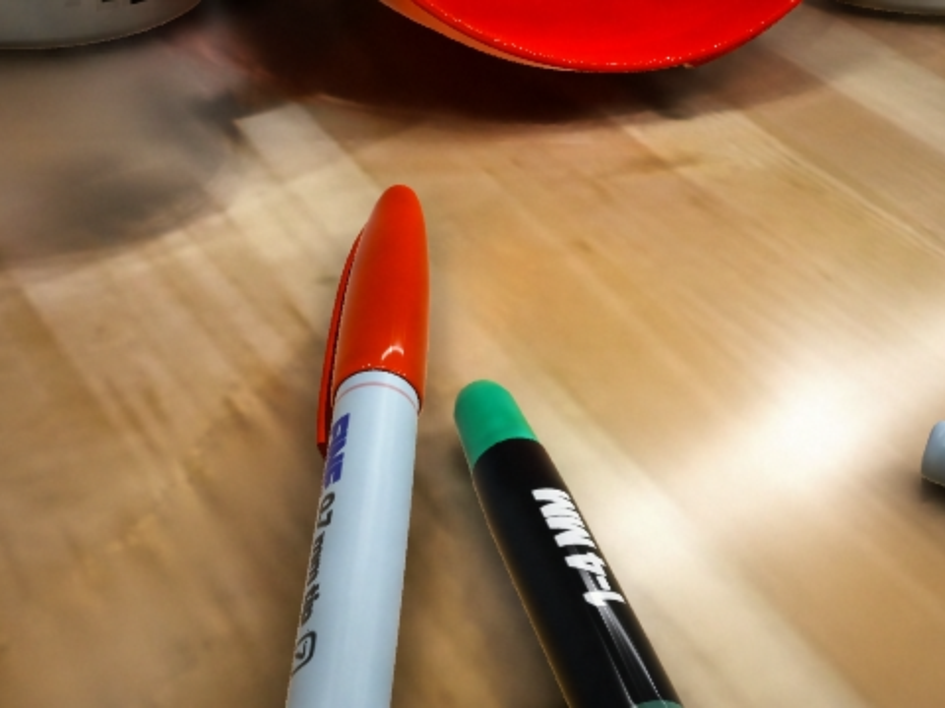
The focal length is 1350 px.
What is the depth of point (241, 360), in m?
0.189
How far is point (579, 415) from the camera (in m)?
0.184
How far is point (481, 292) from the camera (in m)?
0.208
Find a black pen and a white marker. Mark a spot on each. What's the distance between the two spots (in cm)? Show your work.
Black pen: at (503, 445), depth: about 16.0 cm
White marker: at (365, 614), depth: about 13.7 cm
Gap across the image: about 2.0 cm
Depth gap = 16.0 - 13.7 = 2.3 cm
Total distance = sqrt(gap across the image^2 + depth gap^2) = sqrt(2.0^2 + 2.3^2) = 3.0 cm
